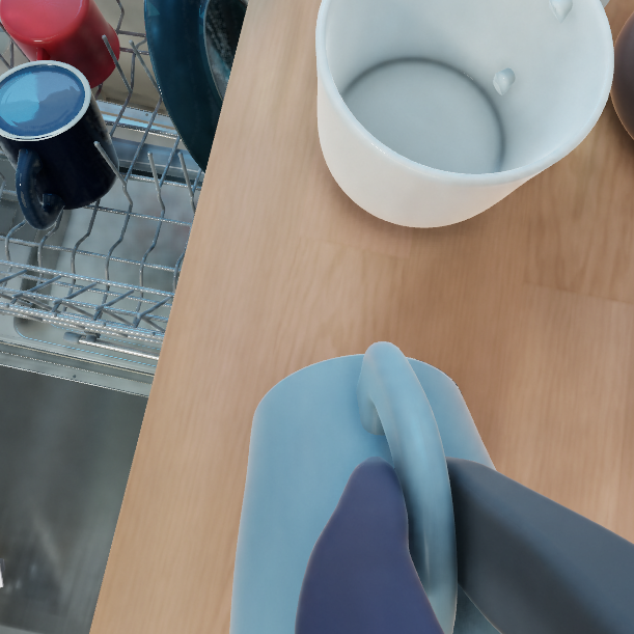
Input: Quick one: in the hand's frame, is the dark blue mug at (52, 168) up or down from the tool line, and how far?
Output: up: 11.9 cm
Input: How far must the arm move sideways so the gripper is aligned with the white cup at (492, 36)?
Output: right: 6.6 cm
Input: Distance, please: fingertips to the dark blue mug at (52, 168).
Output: ~43.7 cm
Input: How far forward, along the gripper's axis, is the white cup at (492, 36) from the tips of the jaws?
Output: ~12.7 cm
